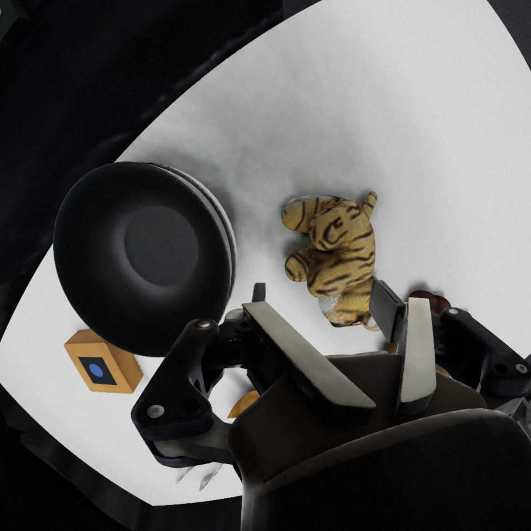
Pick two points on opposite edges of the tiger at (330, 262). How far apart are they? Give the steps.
Physical size ≈ 12.5 cm
Edge pixels: (329, 195), (331, 324)
Size in the image = √((331 - 329)² + (324 - 195)²) = 129 px
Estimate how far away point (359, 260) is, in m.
0.229
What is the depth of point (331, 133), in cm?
24.8
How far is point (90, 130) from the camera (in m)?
0.225
